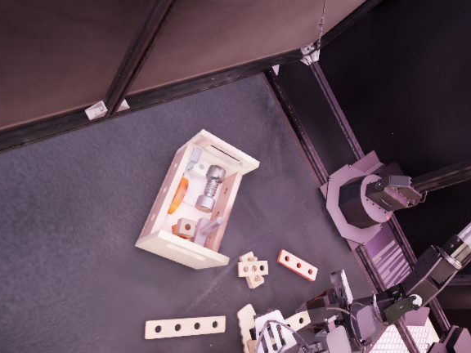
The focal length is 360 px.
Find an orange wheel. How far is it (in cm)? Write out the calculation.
Location: (181, 186)
Endpoints: (171, 214), (186, 178)
Apparent size = sqrt((186 - 171)^2 + (214 - 178)^2) = 39 px
Actual size ≈ 6.8 cm
Distance from the camera = focal length * actual size / apparent size = 360 * 6.8 / 39 = 62.8 cm
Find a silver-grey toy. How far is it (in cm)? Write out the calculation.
Location: (213, 171)
Endpoints: (202, 211), (218, 165)
Apparent size = sqrt((218 - 202)^2 + (211 - 165)^2) = 49 px
Actual size ≈ 9.4 cm
Distance from the camera = focal length * actual size / apparent size = 360 * 9.4 / 49 = 69.1 cm
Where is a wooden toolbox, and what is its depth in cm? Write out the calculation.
Location: (161, 245)
Endpoints: (178, 262), (230, 144)
Apparent size = sqrt((230 - 178)^2 + (262 - 144)^2) = 129 px
Actual size ≈ 23.0 cm
Distance from the camera = focal length * actual size / apparent size = 360 * 23.0 / 129 = 64.2 cm
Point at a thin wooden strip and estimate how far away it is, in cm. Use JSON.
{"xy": [255, 263], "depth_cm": 74.5}
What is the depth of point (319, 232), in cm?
89.5
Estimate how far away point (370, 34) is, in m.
0.891
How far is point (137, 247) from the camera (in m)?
0.640
